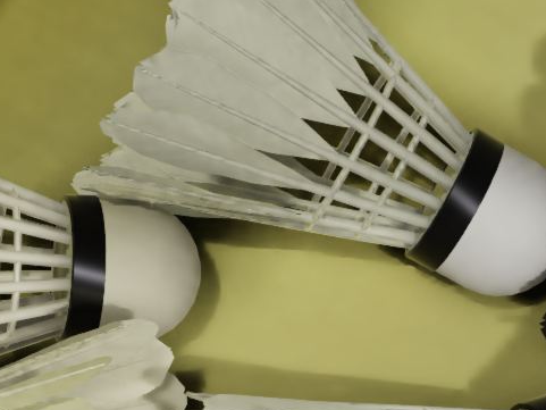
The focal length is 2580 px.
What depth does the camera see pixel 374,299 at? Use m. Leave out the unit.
0.476

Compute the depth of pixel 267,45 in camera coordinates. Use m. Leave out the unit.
0.439

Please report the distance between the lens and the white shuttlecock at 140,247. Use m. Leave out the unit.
0.452

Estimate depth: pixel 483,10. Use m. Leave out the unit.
0.496

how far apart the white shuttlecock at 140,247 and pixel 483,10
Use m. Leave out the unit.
0.089

